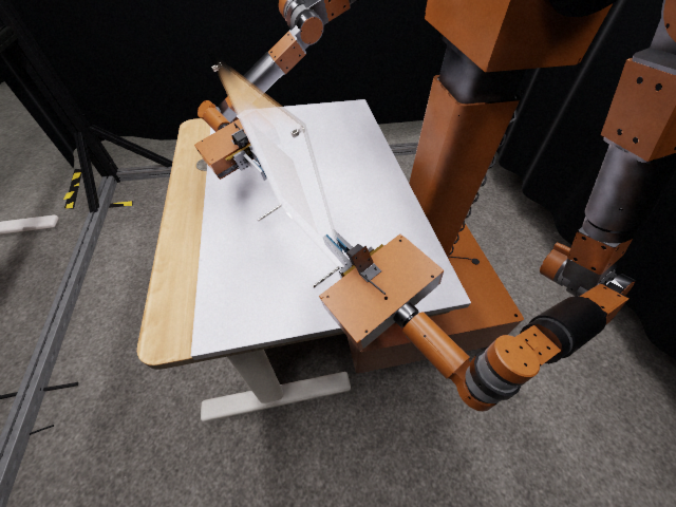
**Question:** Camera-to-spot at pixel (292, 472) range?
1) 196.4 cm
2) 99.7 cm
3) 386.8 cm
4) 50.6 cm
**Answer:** 2

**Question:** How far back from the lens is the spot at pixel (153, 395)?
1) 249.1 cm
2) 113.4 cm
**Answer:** 2

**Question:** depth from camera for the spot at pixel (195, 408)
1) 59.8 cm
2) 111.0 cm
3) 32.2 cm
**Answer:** 2

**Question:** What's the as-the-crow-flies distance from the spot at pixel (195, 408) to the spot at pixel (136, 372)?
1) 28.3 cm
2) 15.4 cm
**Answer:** 1

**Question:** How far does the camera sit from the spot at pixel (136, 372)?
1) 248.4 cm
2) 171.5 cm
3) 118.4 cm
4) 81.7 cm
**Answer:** 3

